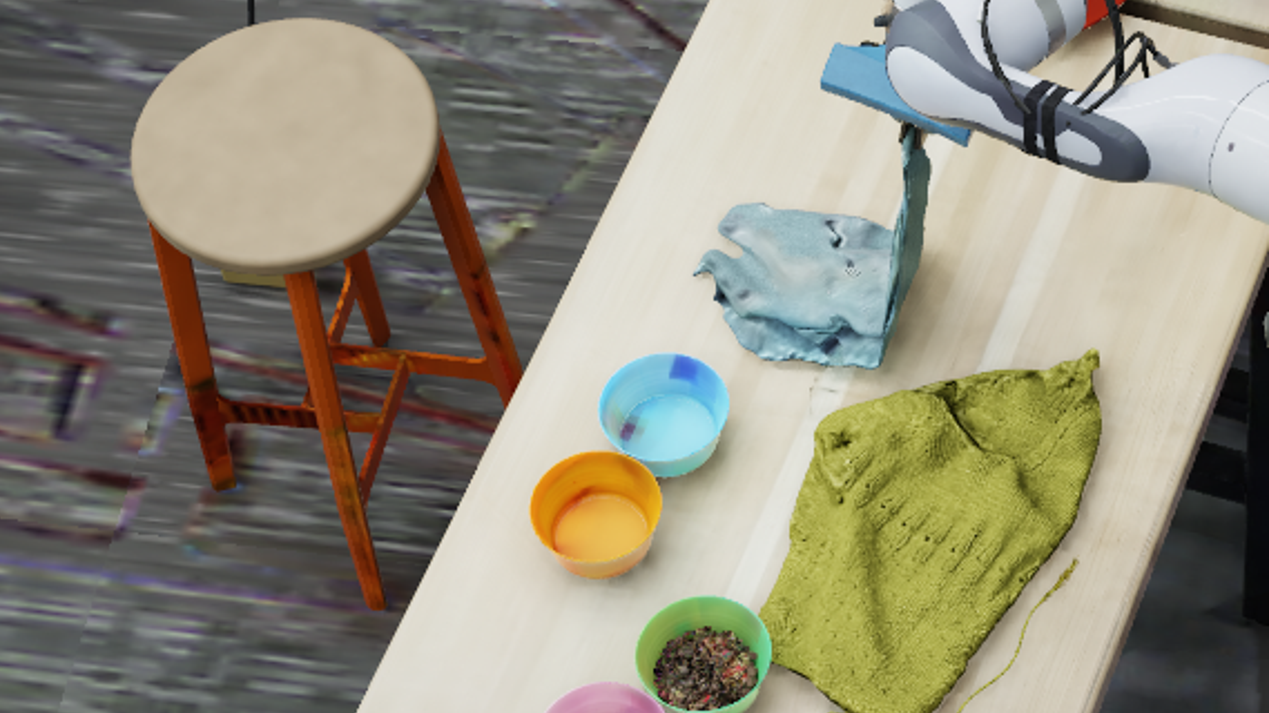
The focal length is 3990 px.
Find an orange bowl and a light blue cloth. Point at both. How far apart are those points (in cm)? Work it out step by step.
Orange bowl: at (618, 502), depth ≈ 358.9 cm
Light blue cloth: at (853, 266), depth ≈ 369.8 cm
Offset across the image ≈ 30.4 cm
Depth offset = 369.8 - 358.9 = 10.9 cm
Straight-line distance = sqrt(offset across the image^2 + depth offset^2) = sqrt(30.4^2 + 10.9^2) = 32.3 cm
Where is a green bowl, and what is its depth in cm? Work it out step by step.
Pixel: (741, 618)
Opposite edges: (659, 610), (751, 702)
Span in pixels = sqrt((751 - 659)^2 + (702 - 610)^2) = 130 px
Actual span ≈ 11.6 cm
Distance from the camera = focal length * actual span / span in pixels = 3990 * 11.6 / 130 = 356.0 cm
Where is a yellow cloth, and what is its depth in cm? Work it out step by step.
Pixel: (908, 522)
Opposite edges: (816, 426), (1036, 574)
Span in pixels = sqrt((1036 - 816)^2 + (574 - 426)^2) = 265 px
Actual span ≈ 24.4 cm
Distance from the camera = focal length * actual span / span in pixels = 3990 * 24.4 / 265 = 367.4 cm
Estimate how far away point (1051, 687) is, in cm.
342.8
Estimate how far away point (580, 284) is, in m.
3.745
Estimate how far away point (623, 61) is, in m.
5.128
